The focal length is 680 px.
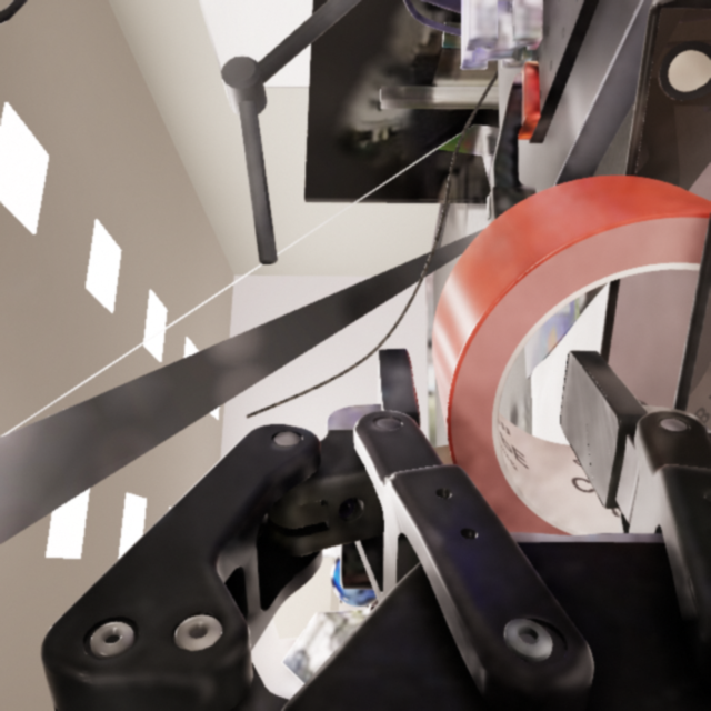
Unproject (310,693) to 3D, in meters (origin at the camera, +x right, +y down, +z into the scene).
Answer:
(-0.005, 0.037, 0.075)

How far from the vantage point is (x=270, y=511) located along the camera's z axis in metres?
0.123

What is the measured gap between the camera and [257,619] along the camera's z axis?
0.361 ft

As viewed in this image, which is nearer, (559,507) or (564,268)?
(564,268)

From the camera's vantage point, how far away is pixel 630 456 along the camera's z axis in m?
0.133

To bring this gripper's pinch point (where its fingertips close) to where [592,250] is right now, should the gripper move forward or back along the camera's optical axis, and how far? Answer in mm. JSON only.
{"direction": "back", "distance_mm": 24}

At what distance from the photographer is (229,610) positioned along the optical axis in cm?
8.3

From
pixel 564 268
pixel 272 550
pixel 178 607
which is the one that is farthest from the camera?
pixel 564 268

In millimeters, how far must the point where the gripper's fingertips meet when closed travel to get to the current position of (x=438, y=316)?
34

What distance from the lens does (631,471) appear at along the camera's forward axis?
0.435 feet

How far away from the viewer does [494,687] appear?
71mm

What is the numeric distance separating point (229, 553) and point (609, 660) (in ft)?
0.168

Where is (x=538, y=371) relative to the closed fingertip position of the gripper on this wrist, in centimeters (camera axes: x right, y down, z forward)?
(11.3, 0.7, 37.3)

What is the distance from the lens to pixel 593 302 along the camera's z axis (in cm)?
41.3

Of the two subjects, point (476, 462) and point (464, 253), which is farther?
point (464, 253)

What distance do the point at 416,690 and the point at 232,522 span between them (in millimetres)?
37

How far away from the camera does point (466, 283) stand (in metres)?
0.182

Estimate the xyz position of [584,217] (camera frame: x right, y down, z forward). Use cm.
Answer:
(5.3, -3.2, 15.8)

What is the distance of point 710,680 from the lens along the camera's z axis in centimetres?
7.4

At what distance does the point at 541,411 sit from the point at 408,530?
16.80 inches

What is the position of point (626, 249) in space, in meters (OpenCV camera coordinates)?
(0.059, -0.023, 0.149)

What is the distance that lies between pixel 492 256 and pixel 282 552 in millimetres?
93

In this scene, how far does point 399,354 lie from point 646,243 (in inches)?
2.35

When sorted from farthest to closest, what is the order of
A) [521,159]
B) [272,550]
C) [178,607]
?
1. [521,159]
2. [272,550]
3. [178,607]

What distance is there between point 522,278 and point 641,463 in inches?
1.98

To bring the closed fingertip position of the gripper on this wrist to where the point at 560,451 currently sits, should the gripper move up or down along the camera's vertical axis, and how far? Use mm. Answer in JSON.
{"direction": "down", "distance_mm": 25}
